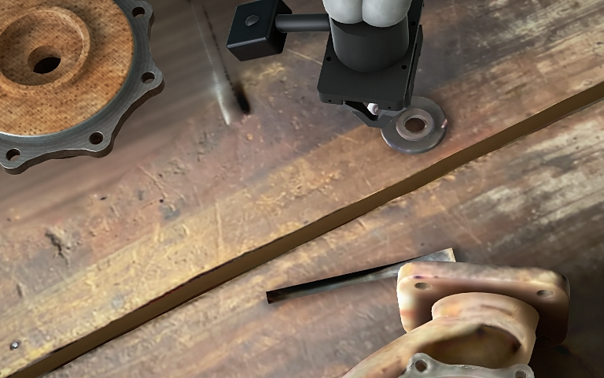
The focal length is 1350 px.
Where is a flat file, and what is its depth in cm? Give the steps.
Location: (271, 296)
Edge pixels: (267, 299), (453, 255)
Size in pixels = √((453 − 267)² + (299 − 255)²) = 191 px
Actual size ≈ 15.0 cm
Depth = focal length × actual size ÷ size in pixels = 1350 × 15.0 ÷ 191 = 106.0 cm
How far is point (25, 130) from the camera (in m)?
1.065
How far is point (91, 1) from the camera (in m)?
1.121
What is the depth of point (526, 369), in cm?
90.3
